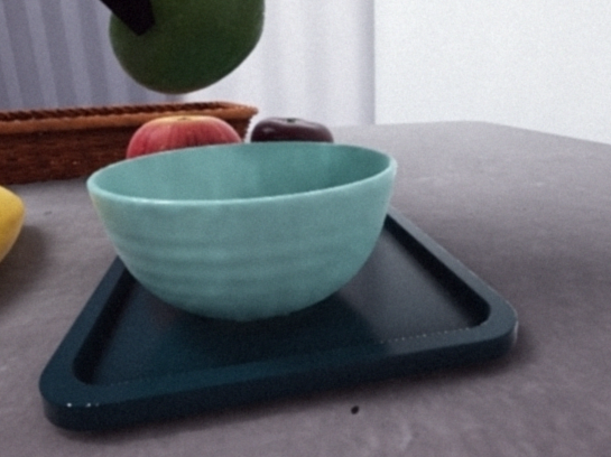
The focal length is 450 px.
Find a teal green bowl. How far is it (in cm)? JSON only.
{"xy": [268, 208], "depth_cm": 13.3}
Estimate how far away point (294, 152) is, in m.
0.24
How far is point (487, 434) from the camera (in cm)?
12.7
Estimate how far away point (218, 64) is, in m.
0.20
